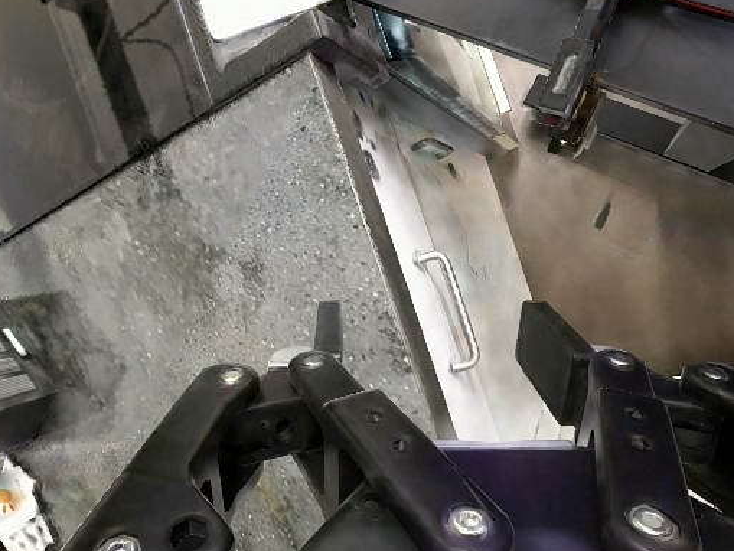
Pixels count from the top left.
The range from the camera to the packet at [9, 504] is 50.8 cm.
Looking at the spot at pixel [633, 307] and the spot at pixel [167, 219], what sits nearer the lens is the spot at pixel [167, 219].
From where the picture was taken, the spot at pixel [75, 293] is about 47.1 cm away.
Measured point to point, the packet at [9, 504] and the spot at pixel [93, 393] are 17.0 cm apart.
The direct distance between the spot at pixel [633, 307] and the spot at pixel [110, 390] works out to 98.2 cm.
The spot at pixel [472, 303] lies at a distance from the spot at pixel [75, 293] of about 43.1 cm.
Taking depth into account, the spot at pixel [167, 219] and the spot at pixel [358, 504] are 37.9 cm apart.
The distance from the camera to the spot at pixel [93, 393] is 47.6 cm.
